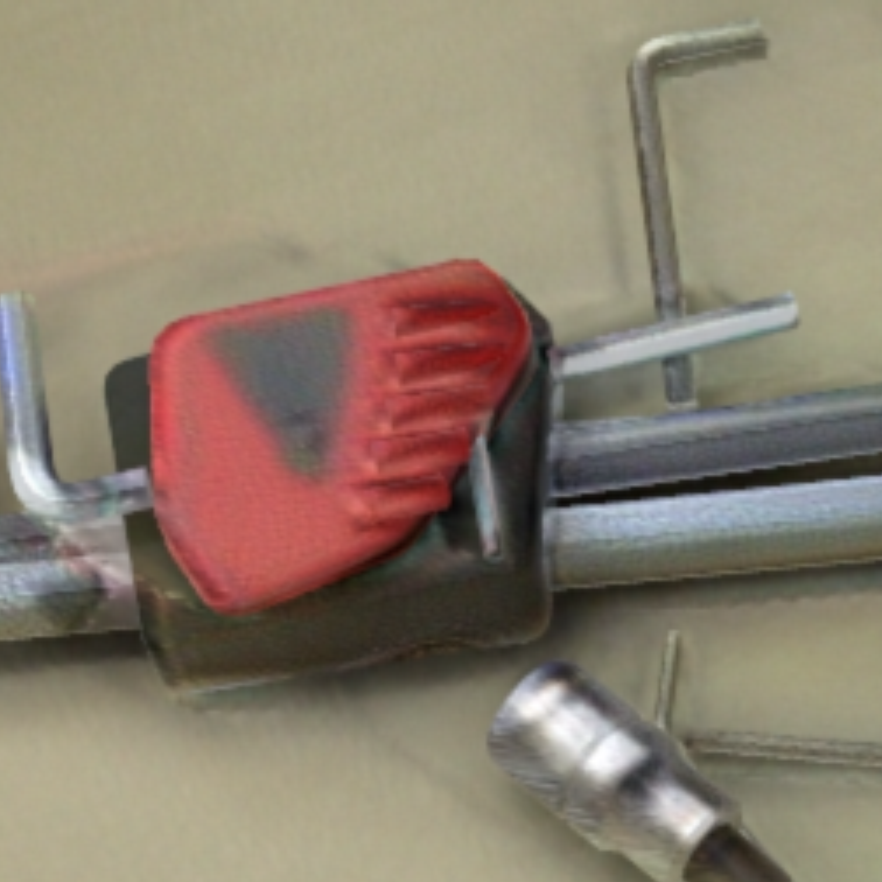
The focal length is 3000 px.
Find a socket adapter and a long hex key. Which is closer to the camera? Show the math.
Socket adapter: at (582, 761), depth ≈ 39.8 cm
Long hex key: at (649, 138), depth ≈ 46.9 cm
Compare the depths: 39.8 < 46.9
Closer: socket adapter
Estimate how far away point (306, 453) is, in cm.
42.2
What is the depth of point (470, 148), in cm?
48.1
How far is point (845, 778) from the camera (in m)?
0.407
